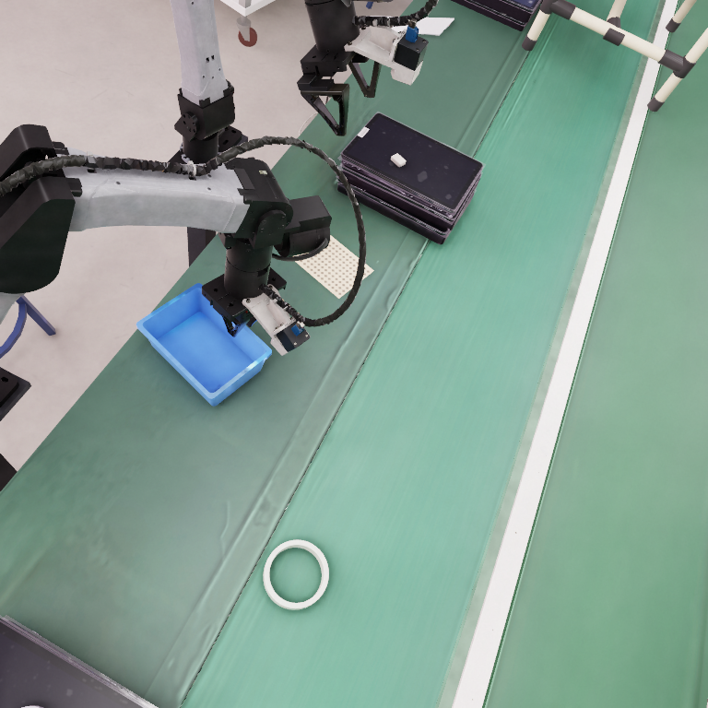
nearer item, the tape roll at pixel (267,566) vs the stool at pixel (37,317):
tape roll
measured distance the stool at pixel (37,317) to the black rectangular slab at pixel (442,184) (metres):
1.14
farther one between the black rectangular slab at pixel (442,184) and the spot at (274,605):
black rectangular slab at pixel (442,184)
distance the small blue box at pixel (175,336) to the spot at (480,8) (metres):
1.28
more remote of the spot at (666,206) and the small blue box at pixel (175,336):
spot at (666,206)
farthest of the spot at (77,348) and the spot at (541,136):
spot at (77,348)
